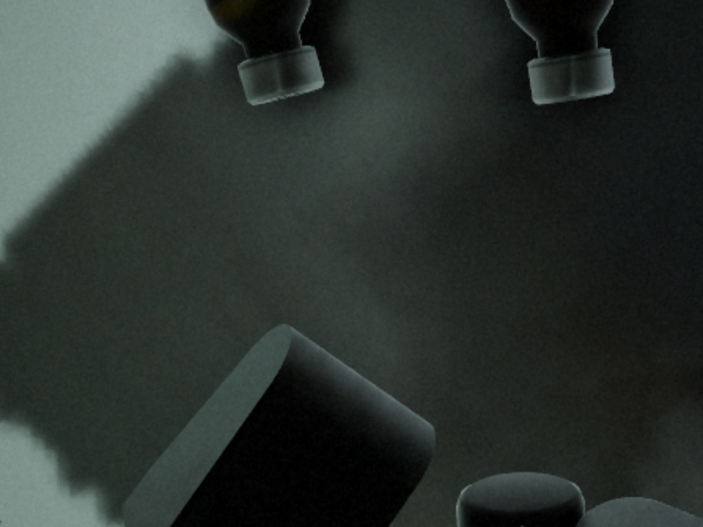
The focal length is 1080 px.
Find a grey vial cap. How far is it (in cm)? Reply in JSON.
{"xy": [576, 76], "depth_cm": 17.4}
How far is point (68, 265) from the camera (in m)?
0.22
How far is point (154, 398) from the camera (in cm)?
22.7
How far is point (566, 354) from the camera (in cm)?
20.6
